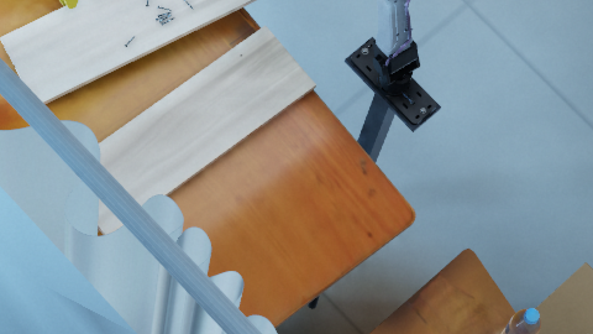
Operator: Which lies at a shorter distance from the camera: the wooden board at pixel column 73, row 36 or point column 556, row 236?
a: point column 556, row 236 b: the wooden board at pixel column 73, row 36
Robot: b
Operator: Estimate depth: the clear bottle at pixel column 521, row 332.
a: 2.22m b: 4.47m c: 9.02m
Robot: b
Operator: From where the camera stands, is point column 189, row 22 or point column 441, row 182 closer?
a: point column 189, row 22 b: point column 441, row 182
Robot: a
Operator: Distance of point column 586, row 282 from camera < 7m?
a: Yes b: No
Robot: a
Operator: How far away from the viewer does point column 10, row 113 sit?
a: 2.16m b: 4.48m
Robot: b
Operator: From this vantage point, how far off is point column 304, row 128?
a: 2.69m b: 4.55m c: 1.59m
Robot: b
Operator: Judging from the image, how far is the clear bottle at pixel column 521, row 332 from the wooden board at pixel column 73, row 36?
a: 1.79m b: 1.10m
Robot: b
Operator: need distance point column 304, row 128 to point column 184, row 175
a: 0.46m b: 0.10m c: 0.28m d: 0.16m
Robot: c
